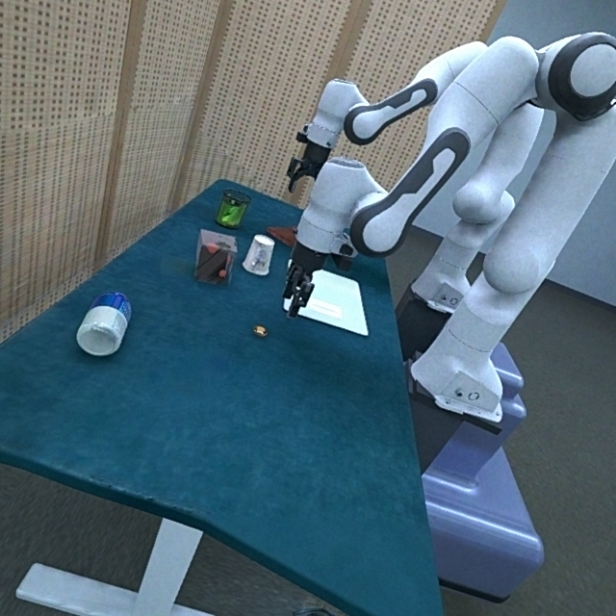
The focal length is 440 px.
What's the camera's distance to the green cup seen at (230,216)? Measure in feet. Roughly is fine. About 4 feet
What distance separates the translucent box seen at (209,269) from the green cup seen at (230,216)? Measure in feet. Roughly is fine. About 1 foot
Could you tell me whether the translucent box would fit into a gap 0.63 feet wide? Yes
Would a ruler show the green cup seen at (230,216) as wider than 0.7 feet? No
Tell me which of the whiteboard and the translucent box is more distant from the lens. The whiteboard
